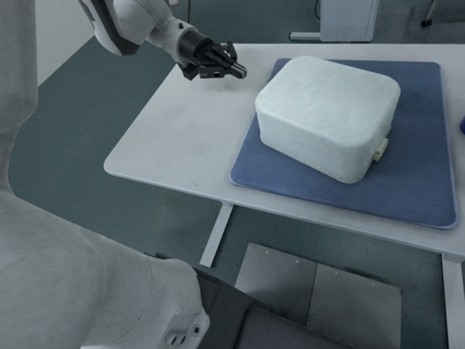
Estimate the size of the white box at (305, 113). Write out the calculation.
Real span ≈ 26.9 cm
Edges: (255, 101), (387, 134)
Apparent span = sqrt((387 - 255)^2 + (134 - 101)^2) = 136 px
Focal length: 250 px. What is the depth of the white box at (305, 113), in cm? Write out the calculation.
Depth = focal length * real span / apparent span = 250 * 26.9 / 136 = 49.4 cm
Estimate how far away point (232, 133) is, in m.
0.66
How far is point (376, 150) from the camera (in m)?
0.50
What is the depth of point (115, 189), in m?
1.60
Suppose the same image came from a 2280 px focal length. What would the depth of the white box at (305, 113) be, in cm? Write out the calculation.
Depth = focal length * real span / apparent span = 2280 * 26.9 / 136 = 451.0 cm
